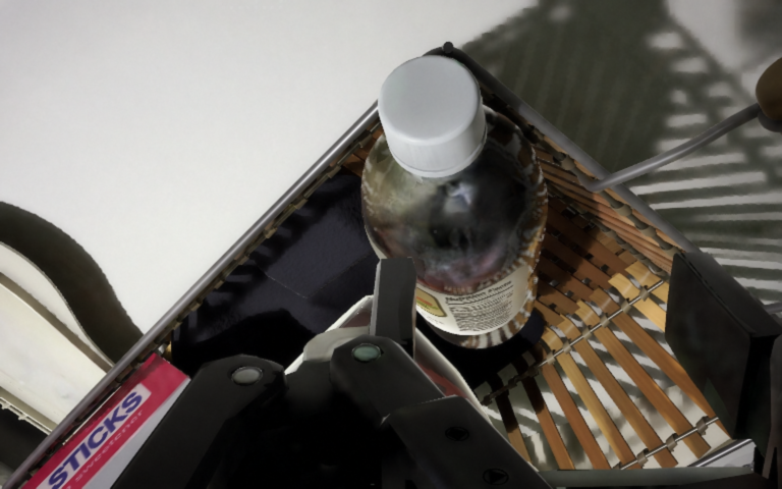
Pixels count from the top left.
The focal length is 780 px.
Which is nearer the gripper, the spot at pixel (611, 231) or the brown wicker basket @ (593, 202)?
Answer:
brown wicker basket @ (593, 202)
Is the fingertip distance to the spot at pixel (342, 6) shorter than 11 centimeters?
Answer:
no
Looking at this frame, how far are the fingertips from the spot at pixel (596, 278)? In centimetres, please.
Answer:
26.0
